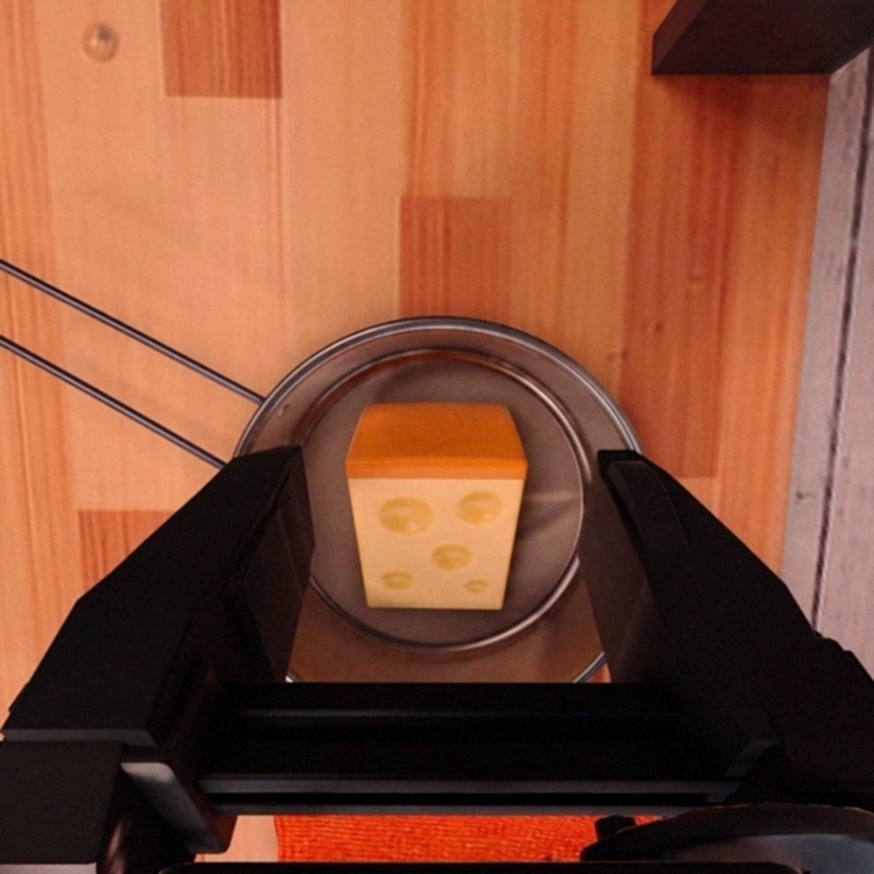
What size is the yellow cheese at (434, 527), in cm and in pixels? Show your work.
Physical size ≈ 5.7 cm
Endpoints: (433, 608), (437, 402)
Size in pixels = sqrt((437 - 433)^2 + (608 - 402)^2) = 206 px
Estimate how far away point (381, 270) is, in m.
0.135
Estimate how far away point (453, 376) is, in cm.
13.7
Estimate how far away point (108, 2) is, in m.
0.126
